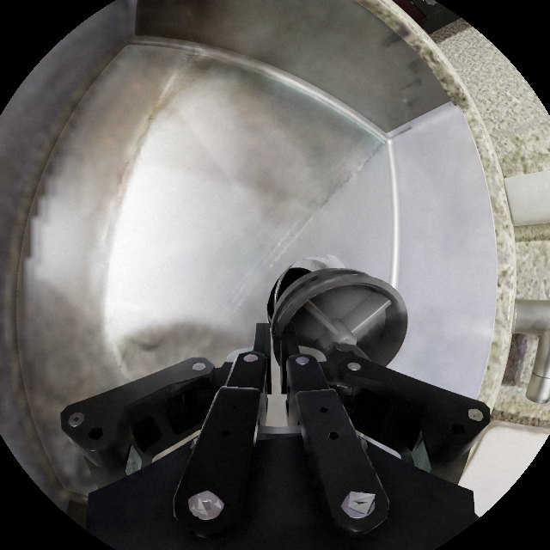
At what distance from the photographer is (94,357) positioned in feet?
0.380

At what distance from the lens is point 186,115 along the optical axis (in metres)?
0.145

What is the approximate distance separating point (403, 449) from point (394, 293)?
76mm

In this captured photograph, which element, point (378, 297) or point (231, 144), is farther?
point (231, 144)

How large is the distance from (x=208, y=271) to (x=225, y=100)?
16.3 centimetres

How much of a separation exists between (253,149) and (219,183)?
4.8cm

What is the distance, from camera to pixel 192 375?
64 millimetres

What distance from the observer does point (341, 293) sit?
4.67 inches

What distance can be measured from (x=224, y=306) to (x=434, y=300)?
211mm

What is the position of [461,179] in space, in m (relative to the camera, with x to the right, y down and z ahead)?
(0.206, -0.106, 0.163)

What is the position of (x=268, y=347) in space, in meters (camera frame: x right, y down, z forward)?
(-0.003, 0.032, 0.092)

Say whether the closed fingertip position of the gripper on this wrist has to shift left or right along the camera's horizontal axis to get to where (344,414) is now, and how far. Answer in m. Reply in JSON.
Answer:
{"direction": "right", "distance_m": 0.017}

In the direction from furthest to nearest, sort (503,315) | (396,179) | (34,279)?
(396,179) → (503,315) → (34,279)

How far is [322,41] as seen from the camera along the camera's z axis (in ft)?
0.411

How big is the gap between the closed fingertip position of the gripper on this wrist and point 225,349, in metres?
0.062

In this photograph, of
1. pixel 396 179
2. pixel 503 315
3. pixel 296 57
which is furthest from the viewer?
pixel 396 179

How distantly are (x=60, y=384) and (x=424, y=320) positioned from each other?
0.350 m

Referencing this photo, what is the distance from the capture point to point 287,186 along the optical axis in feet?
0.621

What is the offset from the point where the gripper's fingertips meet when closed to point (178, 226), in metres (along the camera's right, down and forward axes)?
(-0.072, -0.072, 0.026)

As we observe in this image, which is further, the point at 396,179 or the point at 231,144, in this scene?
the point at 396,179

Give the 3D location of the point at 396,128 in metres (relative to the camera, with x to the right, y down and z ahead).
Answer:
(0.174, -0.209, 0.230)

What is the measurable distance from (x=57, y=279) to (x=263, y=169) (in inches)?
7.58

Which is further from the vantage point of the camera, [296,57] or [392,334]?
[296,57]

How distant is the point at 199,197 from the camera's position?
155 mm

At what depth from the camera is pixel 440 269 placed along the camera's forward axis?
188 mm

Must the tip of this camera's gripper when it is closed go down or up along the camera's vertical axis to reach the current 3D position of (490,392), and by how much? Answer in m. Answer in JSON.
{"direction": "down", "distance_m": 0.075}

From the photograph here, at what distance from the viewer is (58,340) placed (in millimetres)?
101
